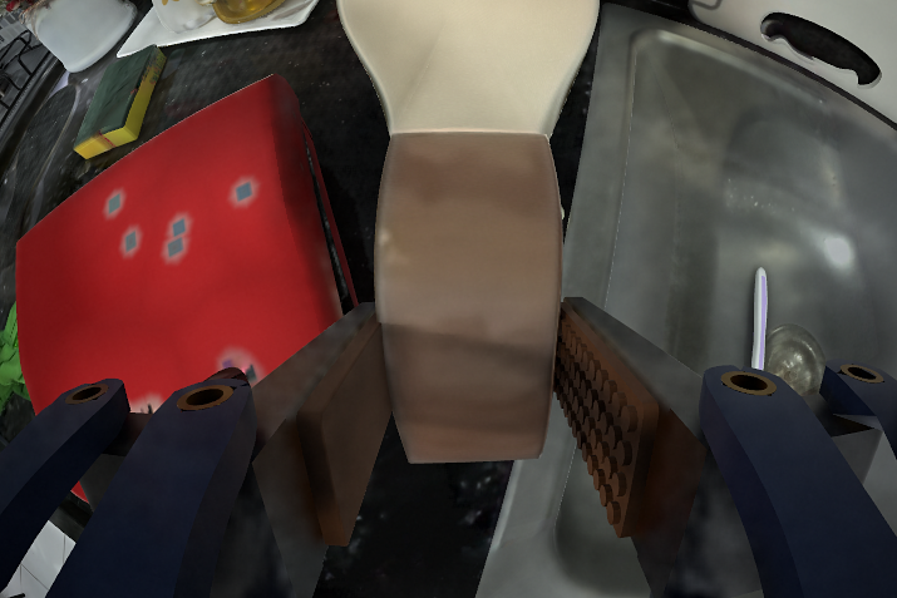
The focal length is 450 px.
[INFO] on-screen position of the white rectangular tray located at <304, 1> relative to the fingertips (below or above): above
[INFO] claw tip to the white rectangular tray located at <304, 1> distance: 0.41 metres
